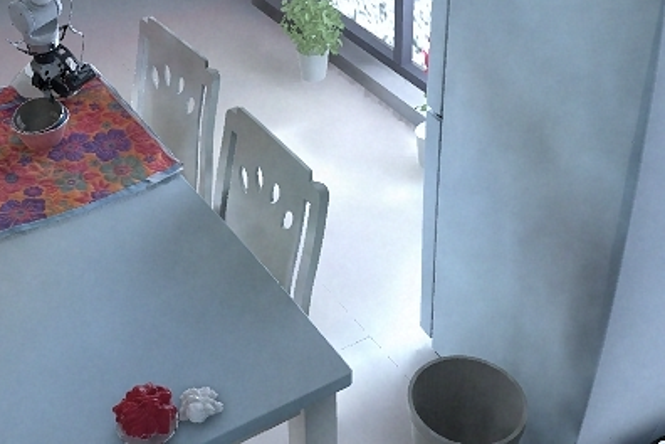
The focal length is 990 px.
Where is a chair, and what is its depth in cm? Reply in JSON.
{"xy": [249, 147], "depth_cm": 215.1}
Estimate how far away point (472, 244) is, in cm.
237.6
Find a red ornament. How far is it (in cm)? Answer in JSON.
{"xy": [140, 422], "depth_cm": 160.9}
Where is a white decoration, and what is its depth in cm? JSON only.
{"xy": [193, 407], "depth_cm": 166.1}
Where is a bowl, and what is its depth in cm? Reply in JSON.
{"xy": [37, 116], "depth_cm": 241.1}
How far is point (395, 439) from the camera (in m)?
2.53
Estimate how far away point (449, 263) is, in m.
2.51
